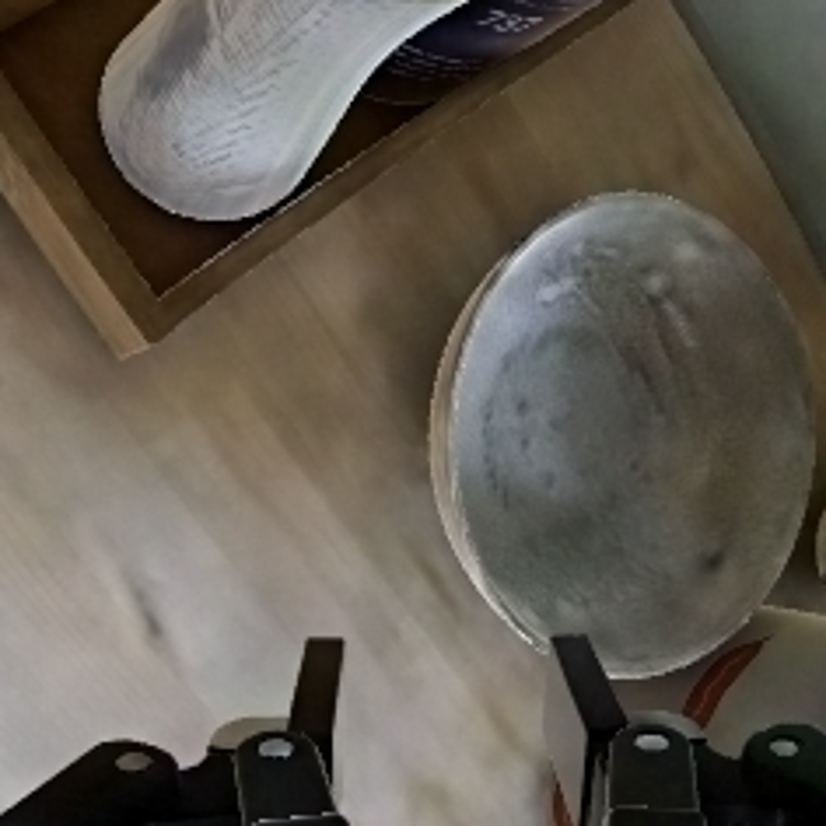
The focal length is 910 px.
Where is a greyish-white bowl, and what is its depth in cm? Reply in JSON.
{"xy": [551, 390], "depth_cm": 29.5}
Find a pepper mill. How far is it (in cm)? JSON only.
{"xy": [281, 50], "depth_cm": 16.4}
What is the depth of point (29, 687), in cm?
22.1
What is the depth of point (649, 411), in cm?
30.7
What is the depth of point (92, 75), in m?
0.23
